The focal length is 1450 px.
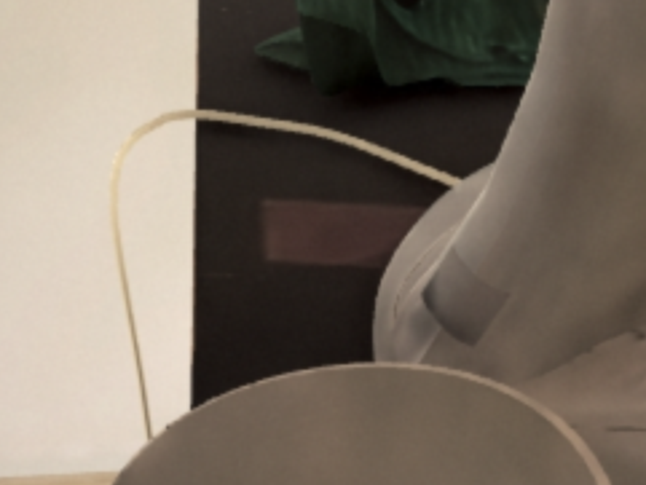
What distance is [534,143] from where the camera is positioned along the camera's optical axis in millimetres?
437

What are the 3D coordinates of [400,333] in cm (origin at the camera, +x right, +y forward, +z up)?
(2.5, 46.7, -2.9)

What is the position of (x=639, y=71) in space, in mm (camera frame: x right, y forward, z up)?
(91, 417, 49)

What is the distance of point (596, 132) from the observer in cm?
42.4

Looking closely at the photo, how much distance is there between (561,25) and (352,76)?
232mm

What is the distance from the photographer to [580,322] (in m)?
0.442

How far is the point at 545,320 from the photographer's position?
438 millimetres

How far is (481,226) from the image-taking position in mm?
454

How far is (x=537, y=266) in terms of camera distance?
43.7 cm

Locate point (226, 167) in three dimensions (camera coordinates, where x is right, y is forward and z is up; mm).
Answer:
(-41, 622, 32)

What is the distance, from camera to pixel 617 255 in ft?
1.444

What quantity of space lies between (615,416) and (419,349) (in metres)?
0.066

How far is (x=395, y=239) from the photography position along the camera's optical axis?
0.570m

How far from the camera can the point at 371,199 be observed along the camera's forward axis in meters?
0.596
